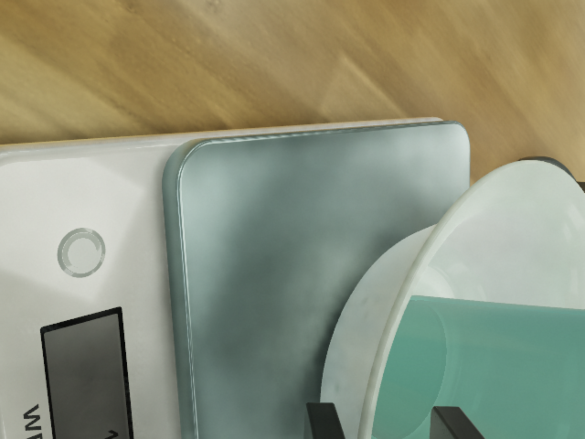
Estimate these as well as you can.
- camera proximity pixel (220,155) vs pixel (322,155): pixel (220,155)
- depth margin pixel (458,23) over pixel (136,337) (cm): 12.2
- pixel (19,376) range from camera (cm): 15.1
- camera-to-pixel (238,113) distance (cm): 21.0
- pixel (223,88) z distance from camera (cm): 20.5
